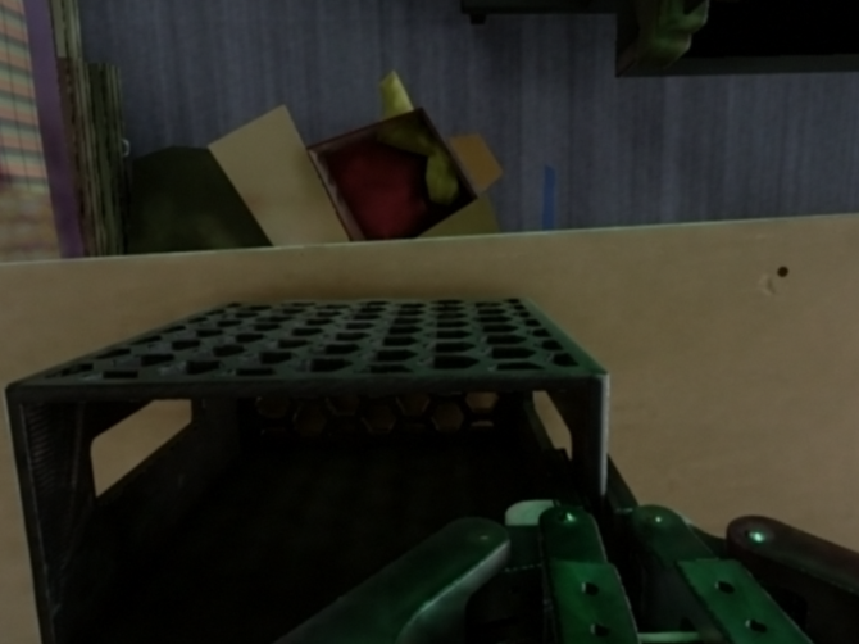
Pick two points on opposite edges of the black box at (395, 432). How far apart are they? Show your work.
Real size ≈ 14.0 cm
Edge pixels: (29, 569), (593, 358)
Size in the image = √((593 − 29)² + (569 − 358)²) = 602 px
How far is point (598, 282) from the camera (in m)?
0.269
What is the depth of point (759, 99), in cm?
109.2
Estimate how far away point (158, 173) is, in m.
1.012
